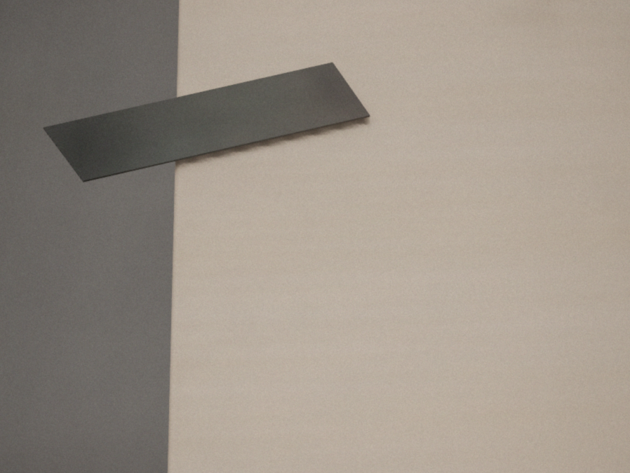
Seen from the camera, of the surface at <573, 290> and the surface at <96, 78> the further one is the surface at <96, 78>.
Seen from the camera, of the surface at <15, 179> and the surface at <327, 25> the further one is the surface at <15, 179>.
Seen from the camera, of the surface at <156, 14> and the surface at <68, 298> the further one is the surface at <156, 14>.
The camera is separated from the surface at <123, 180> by 120.0 cm.
